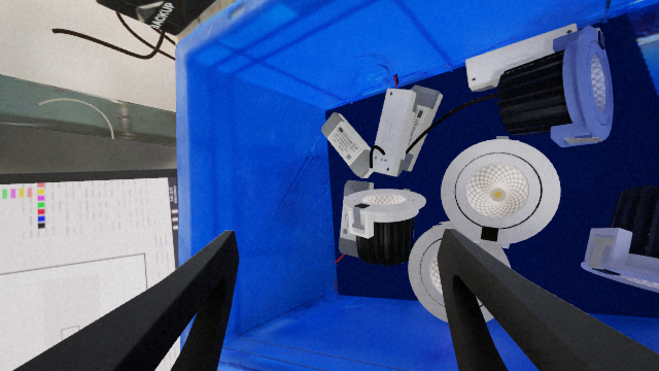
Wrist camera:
From where the picture was taken, the surface at (352, 246) is about 41.0 centimetres away.
Depth-wise, of the upturned driver box near (399, 126) and the led light near (491, 200), the nearer is the led light.
Between the white driver box near (356, 144) and the surface at (397, 314), the lens is nearest to the surface at (397, 314).
Measured from the camera, the farther of the surface at (416, 26) and the surface at (138, 276) is the surface at (138, 276).
From where the picture was taken, the surface at (605, 231) is about 23.9 centimetres away.
The camera is separated from the surface at (307, 290) by 39.6 centimetres.
